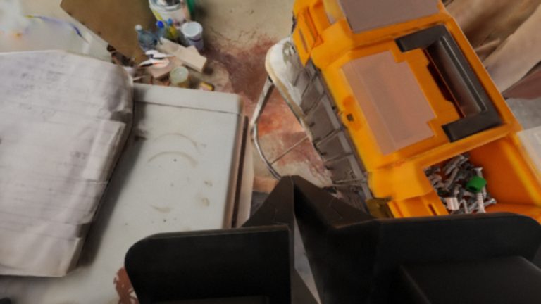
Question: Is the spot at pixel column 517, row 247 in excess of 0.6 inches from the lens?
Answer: yes

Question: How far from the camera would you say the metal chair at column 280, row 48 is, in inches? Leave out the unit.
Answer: 18.0

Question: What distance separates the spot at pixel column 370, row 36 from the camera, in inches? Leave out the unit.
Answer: 9.9

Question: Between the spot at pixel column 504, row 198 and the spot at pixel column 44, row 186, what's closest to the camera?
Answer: spot at pixel column 44, row 186

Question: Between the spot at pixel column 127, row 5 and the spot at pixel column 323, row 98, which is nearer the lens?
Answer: spot at pixel column 323, row 98

